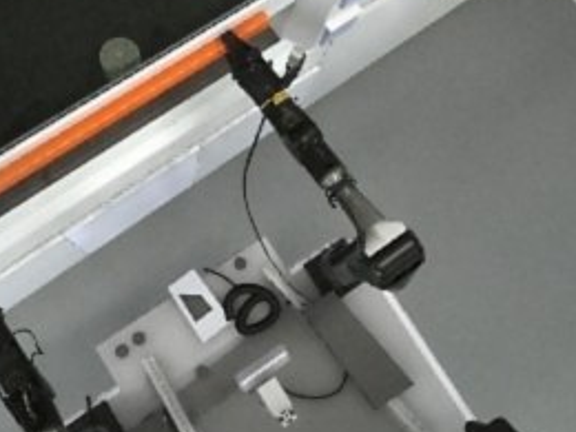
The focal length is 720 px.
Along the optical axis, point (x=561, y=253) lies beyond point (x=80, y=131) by 1.33 m.
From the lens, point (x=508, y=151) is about 2.54 m away.
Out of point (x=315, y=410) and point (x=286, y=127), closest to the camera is point (x=286, y=127).
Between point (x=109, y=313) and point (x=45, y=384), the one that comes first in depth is point (x=45, y=384).
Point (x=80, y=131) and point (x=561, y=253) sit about 1.88 m from each other.
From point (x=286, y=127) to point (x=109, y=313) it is 1.25 m.
